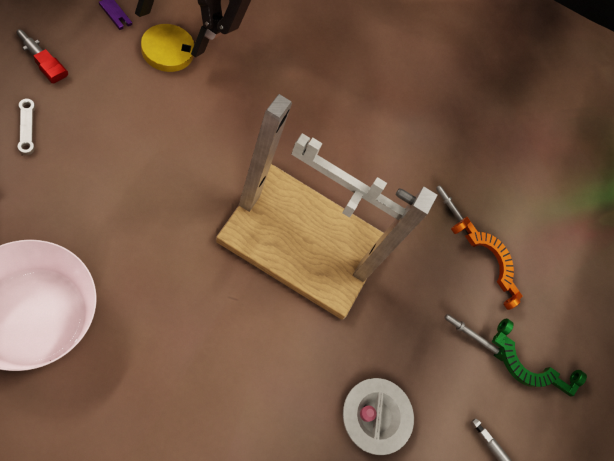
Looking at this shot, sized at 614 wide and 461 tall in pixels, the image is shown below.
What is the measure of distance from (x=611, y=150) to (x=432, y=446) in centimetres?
48.8

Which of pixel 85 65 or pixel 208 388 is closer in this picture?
pixel 208 388

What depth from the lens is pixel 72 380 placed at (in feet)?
1.897

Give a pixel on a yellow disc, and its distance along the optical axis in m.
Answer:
(177,48), 0.738 m

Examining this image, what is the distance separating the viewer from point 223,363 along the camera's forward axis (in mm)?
616

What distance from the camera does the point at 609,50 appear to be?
92.4 cm

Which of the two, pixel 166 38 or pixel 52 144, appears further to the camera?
pixel 166 38

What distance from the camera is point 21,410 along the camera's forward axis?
0.559 m

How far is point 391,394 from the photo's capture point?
629 millimetres

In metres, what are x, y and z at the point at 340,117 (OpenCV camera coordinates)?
(0.041, -0.140, 0.766)

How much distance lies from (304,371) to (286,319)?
0.057 metres

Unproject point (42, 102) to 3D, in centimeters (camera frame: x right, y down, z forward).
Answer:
(-29.1, -14.1, 68.4)

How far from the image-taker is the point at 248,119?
73.5 cm

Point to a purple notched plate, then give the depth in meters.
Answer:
(115, 10), 0.748 meters

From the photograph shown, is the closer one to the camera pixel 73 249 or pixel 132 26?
pixel 73 249

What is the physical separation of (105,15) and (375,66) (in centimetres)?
34.0

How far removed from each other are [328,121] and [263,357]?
0.301 metres

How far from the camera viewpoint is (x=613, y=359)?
716 mm

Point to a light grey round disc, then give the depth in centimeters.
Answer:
(388, 400), 63.0 centimeters

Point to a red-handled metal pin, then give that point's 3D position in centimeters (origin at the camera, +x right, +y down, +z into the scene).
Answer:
(42, 59), at (-29.4, -19.0, 69.1)

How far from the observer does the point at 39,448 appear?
0.550 m
